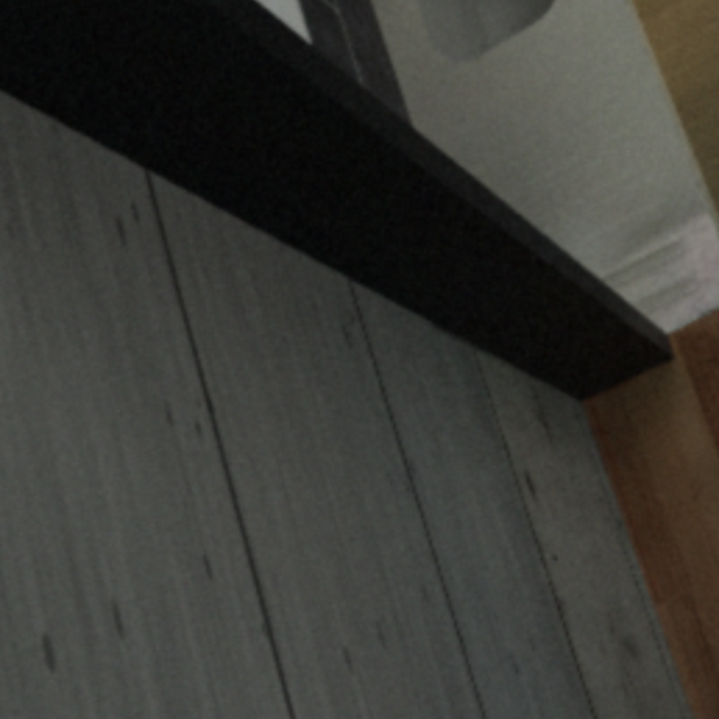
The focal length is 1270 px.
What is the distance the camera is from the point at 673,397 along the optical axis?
558 millimetres

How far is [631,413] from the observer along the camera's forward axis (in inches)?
22.29

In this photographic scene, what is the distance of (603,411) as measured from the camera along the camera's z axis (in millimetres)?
573

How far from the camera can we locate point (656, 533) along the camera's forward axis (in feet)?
1.796
